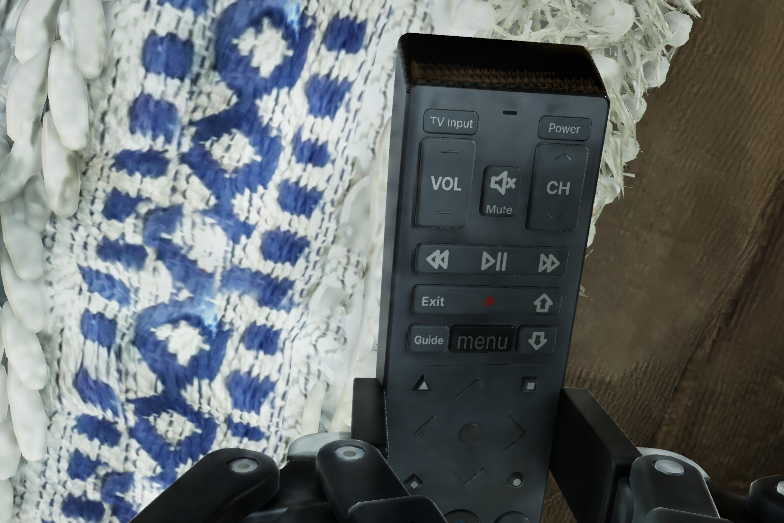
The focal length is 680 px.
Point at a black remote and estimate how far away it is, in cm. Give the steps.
Pixel: (522, 203)
Edges: (380, 297), (575, 312)
Span in the image = sqrt((575 - 380)**2 + (312 - 297)**2) = 196 px
Actual span ~ 4.5 cm
Depth = focal length * actual span / span in the image = 680 * 4.5 / 196 = 15.6 cm
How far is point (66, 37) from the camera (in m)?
0.227
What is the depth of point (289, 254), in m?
0.254
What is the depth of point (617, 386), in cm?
40.7
